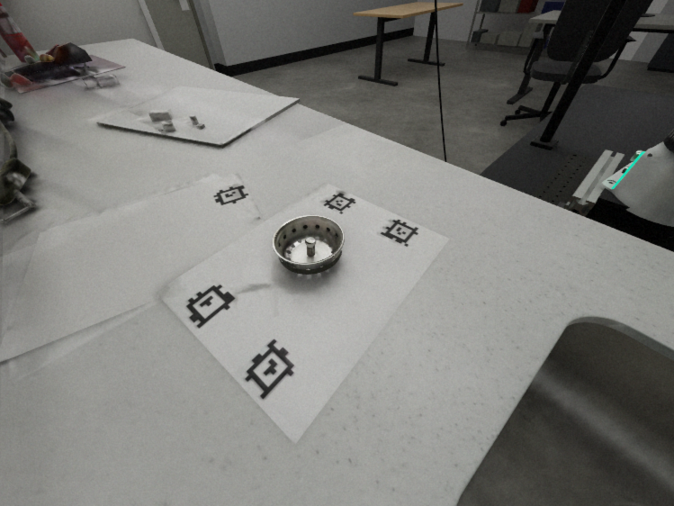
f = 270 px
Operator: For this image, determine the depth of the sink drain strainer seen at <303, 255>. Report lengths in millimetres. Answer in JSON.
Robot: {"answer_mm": 324}
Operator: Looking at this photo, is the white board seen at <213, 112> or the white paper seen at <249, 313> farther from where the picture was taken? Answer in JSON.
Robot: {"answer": "white board"}
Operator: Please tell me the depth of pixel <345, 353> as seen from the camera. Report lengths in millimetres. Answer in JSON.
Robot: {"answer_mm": 243}
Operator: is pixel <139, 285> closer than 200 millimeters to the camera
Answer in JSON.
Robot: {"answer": false}
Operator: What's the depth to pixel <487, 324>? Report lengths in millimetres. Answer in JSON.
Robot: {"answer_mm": 259}
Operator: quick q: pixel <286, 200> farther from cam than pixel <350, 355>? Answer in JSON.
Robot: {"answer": true}
